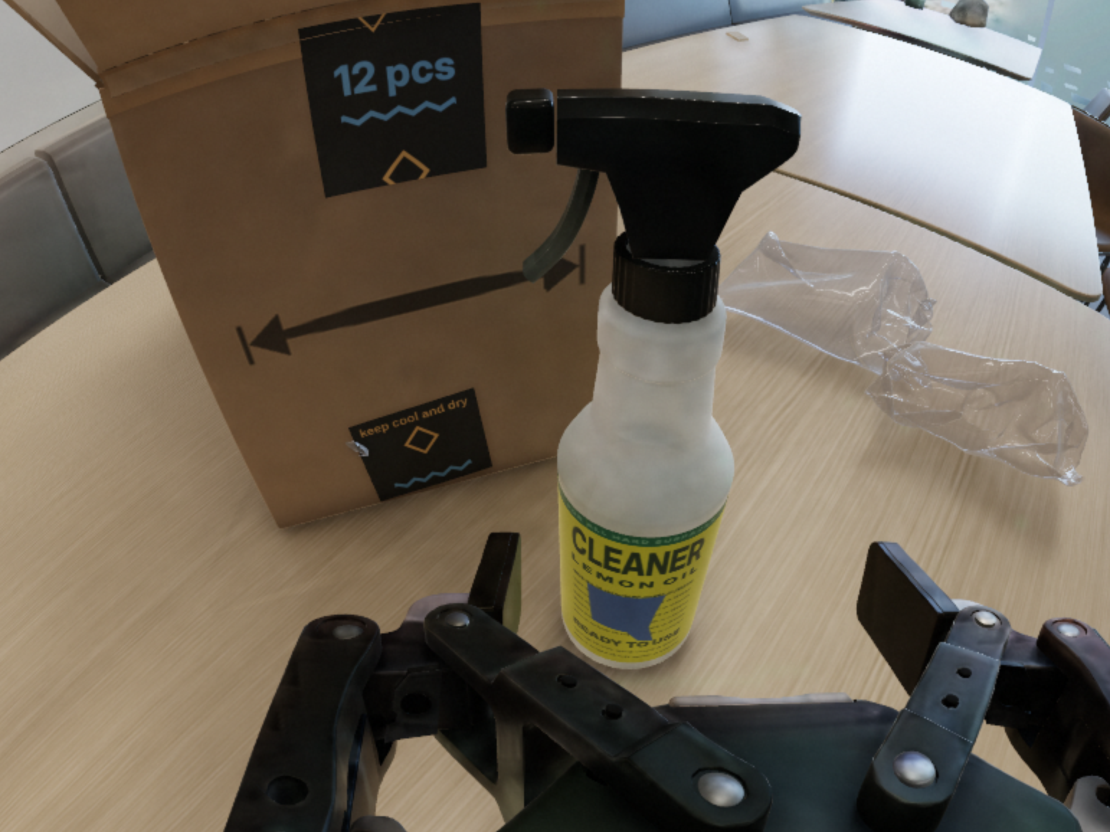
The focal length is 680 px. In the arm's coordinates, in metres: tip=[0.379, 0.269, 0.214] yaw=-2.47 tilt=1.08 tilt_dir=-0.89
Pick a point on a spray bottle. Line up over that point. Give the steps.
Spray bottle: pixel (652, 511)
Spot straight below the gripper: (639, 751)
Gap right in the image ≈ -0.004 m
Gap up in the image ≈ 0.042 m
Image right, in the arm's axes = (cos(yaw), sin(yaw)) = (cos(-2.47), sin(-2.47)) = (-0.783, -0.622)
Image up, in the arm's axes = (-sin(yaw), cos(yaw)) = (0.622, -0.783)
Move = gap right * image right + gap up * image up = -0.004 * (-0.783, -0.622) + 0.042 * (0.622, -0.783) = (0.029, -0.030) m
Target = tip + move = (0.379, 0.269) + (0.029, -0.030) = (0.408, 0.239) m
Length of the move = sqrt(0.029^2 + (-0.030)^2) = 0.042 m
Lined up before moving (within 0.02 m)? 0.042 >= 0.02, so no
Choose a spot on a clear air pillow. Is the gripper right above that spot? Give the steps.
Clear air pillow: pixel (1022, 435)
Spot straight below the gripper: (639, 751)
Gap right in the image ≈ 0.233 m
Gap up in the image ≈ 0.152 m
Image right, in the arm's axes = (cos(yaw), sin(yaw)) = (cos(-2.47), sin(-2.47)) = (-0.783, -0.622)
Image up, in the arm's axes = (-sin(yaw), cos(yaw)) = (0.622, -0.783)
Move = gap right * image right + gap up * image up = 0.233 * (-0.783, -0.622) + 0.152 * (0.622, -0.783) = (-0.088, -0.264) m
Target = tip + move = (0.379, 0.269) + (-0.088, -0.264) = (0.291, 0.005) m
Length of the move = sqrt((-0.088)^2 + (-0.264)^2) = 0.278 m
Lined up (within 0.02 m)? 0.278 >= 0.02, so no
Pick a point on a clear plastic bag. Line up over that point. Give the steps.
Clear plastic bag: pixel (793, 294)
Spot straight below the gripper: (639, 751)
Gap right in the image ≈ 0.115 m
Gap up in the image ≈ 0.288 m
Image right, in the arm's axes = (cos(yaw), sin(yaw)) = (cos(-2.47), sin(-2.47)) = (-0.783, -0.622)
Image up, in the arm's axes = (-sin(yaw), cos(yaw)) = (0.622, -0.783)
Move = gap right * image right + gap up * image up = 0.115 * (-0.783, -0.622) + 0.288 * (0.622, -0.783) = (0.089, -0.297) m
Target = tip + move = (0.379, 0.269) + (0.089, -0.297) = (0.468, -0.028) m
Length of the move = sqrt(0.089^2 + (-0.297)^2) = 0.310 m
Lined up before moving (within 0.02 m)? 0.310 >= 0.02, so no
